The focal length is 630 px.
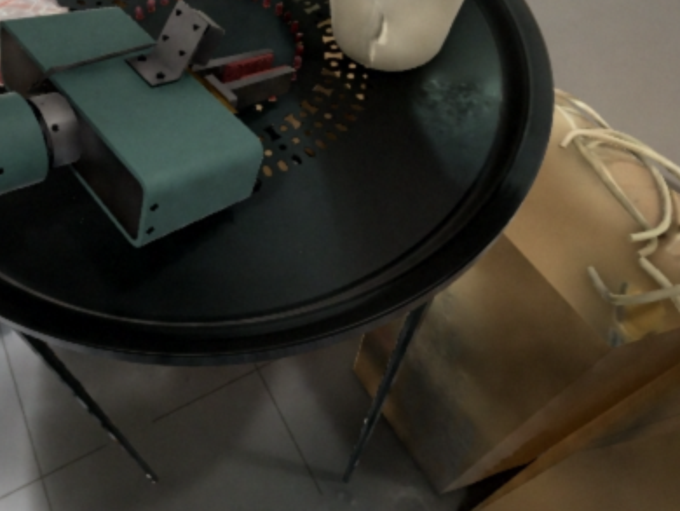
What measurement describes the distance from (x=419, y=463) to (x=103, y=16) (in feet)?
3.009

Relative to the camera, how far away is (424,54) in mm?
448

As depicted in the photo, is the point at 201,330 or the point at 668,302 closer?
the point at 201,330

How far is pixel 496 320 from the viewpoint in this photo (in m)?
0.645

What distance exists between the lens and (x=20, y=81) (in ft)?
1.089

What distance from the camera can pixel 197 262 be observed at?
0.367 metres

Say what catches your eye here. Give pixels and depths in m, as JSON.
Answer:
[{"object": "white cable", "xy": [604, 129], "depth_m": 0.630}]

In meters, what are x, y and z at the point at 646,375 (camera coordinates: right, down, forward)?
(0.311, 0.121, 0.706)

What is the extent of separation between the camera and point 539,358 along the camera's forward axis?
2.009 ft

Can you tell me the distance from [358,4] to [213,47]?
0.119 m

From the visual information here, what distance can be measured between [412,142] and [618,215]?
262 mm

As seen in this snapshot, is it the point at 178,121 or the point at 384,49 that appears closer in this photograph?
the point at 178,121

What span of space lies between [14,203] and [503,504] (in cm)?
66.6

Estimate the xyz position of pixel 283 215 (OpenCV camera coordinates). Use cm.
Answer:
(-3.5, -2.5, 38.8)

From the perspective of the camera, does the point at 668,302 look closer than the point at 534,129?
No

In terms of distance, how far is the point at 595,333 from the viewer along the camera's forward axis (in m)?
0.525

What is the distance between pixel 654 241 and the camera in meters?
0.561

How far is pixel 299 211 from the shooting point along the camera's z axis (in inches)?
15.34
